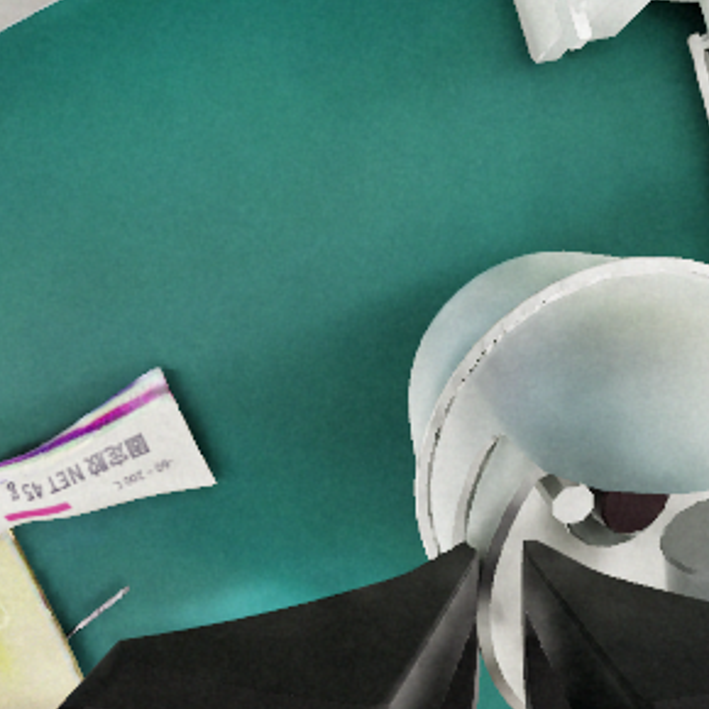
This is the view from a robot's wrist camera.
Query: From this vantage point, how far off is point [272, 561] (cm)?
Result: 26.9
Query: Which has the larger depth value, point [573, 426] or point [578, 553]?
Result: point [578, 553]
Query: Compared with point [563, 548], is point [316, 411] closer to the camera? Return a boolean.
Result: false
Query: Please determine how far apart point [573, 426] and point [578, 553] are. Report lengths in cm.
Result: 6.9
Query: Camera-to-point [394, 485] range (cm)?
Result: 26.2
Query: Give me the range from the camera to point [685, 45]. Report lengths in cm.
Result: 22.5
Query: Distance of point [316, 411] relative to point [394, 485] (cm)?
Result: 4.5
